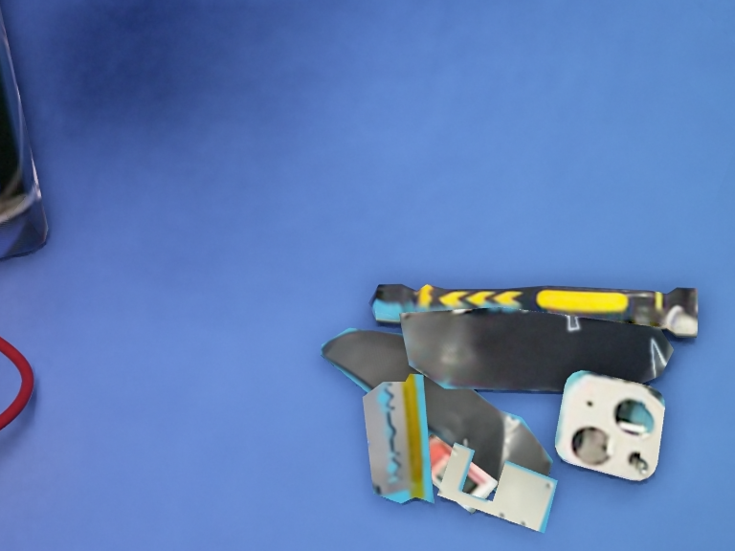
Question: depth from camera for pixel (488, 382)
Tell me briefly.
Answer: Roughly 53.7 cm from the viewpoint.

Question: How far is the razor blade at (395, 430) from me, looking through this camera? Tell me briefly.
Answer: Somewhere near 53.3 cm.

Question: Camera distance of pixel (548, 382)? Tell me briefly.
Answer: Its depth is about 53.4 cm.

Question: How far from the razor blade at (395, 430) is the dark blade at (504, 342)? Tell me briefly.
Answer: 5.1 cm or so.

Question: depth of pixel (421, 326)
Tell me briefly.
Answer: Roughly 53.8 cm from the viewpoint.

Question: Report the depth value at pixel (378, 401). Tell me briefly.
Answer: Around 53.8 cm.

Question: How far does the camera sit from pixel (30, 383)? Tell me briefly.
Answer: The camera is 54.5 cm from pixel (30, 383).

